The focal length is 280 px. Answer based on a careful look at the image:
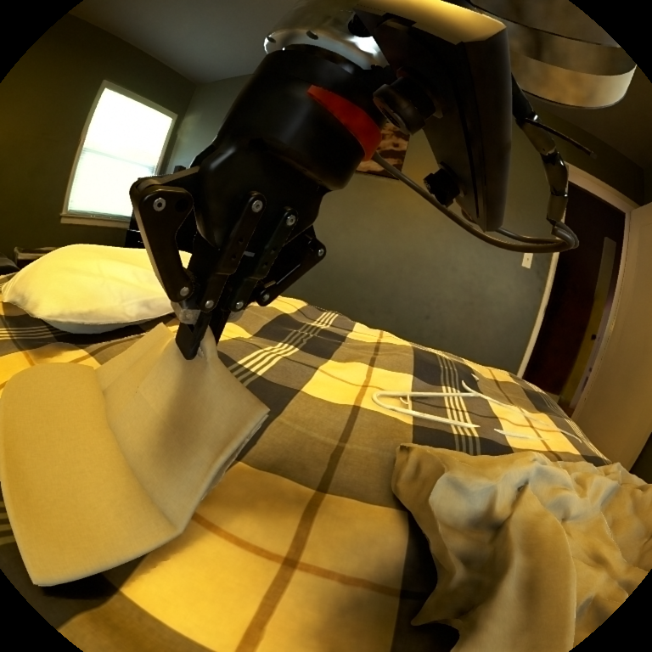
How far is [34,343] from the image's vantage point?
0.235m

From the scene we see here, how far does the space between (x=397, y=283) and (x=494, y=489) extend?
5.696 ft

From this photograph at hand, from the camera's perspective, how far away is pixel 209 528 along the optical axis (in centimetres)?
14.2

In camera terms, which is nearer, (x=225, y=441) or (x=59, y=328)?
(x=225, y=441)

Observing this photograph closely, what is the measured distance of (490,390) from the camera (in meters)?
0.520

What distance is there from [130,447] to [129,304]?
1.014 feet

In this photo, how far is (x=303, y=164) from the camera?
0.102m

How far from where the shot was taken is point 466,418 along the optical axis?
14.89 inches

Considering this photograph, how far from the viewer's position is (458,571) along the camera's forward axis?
0.113 metres

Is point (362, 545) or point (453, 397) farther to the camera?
point (453, 397)

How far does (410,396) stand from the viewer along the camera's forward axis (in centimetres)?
41.4

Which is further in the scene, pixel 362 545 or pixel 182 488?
pixel 362 545

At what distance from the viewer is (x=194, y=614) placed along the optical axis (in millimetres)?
82

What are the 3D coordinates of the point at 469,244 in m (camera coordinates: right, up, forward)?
(0.958, 0.540, 1.644)

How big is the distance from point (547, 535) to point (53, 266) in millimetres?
687

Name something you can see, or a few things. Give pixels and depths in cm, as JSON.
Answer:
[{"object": "white pillow", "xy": [103, 299], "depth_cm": 31.9}, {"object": "folded cloth square", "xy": [120, 451], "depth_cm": 13.8}, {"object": "white clothes hanger", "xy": [425, 415], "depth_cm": 35.8}]

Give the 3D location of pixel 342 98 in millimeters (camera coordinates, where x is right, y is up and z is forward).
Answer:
(7, 90, 85)

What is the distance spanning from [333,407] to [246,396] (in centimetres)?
20.3
